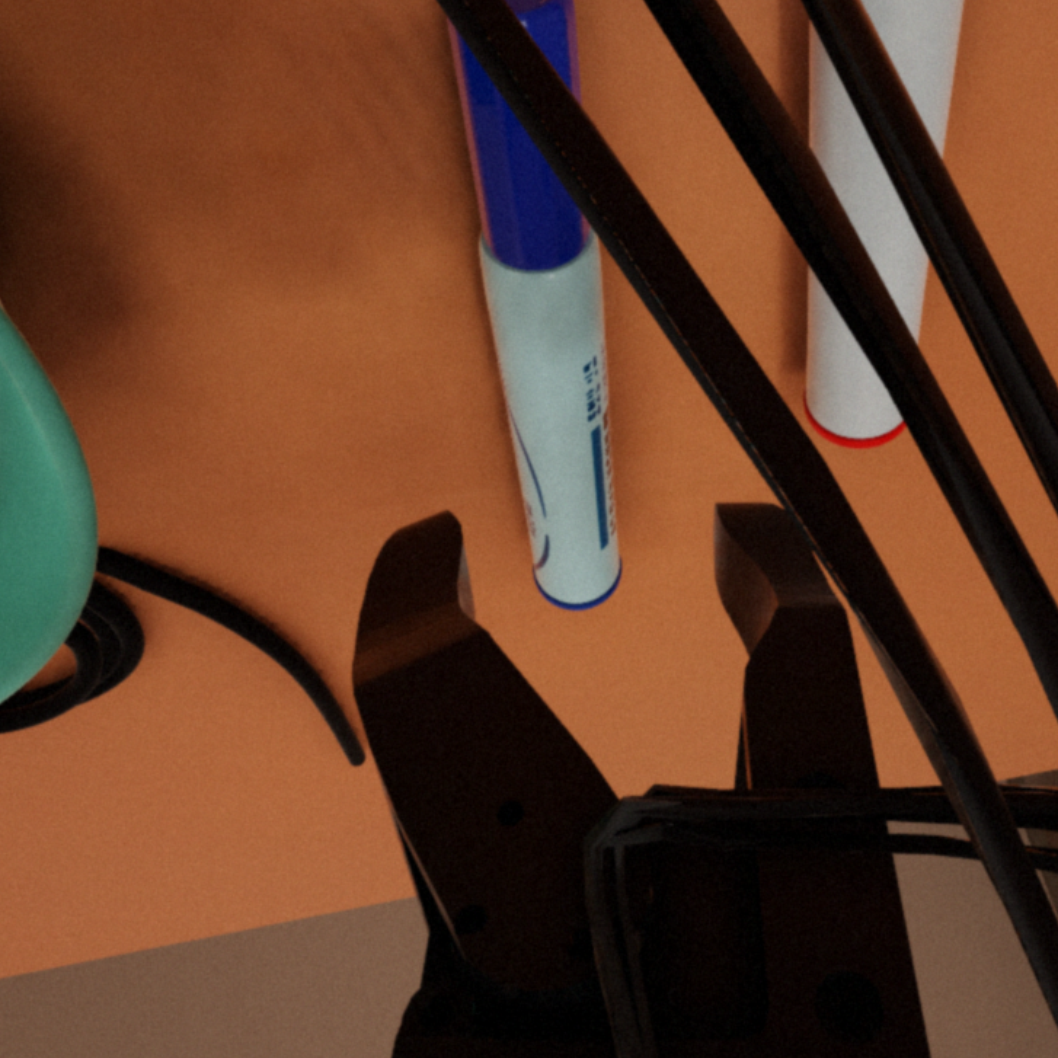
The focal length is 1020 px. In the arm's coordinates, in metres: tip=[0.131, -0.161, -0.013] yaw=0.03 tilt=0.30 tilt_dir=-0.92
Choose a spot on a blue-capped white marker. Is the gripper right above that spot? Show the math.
Blue-capped white marker: at (546, 312)
Going straight down, the gripper lands at: (574, 353)
Offset right in the picture ≈ -0.003 m
Offset up in the picture ≈ 0.010 m
Picture right, in the arm's axes = (cos(yaw), sin(yaw)) = (cos(0.03), sin(0.03)) = (1.000, 0.030)
Picture up, in the arm's axes = (-sin(yaw), cos(yaw)) = (-0.030, 1.000)
Move = offset right × picture right + offset up × picture up = -0.003 × (1.000, 0.030) + 0.010 × (-0.030, 1.000) = (-0.003, 0.010) m
Goal = tip + move = (0.131, -0.161) + (-0.003, 0.010) = (0.128, -0.151) m
Distance to move = √((-0.003)² + 0.010²) = 0.010 m
Lined up (within 0.02 m)? 0.010 < 0.02, so yes
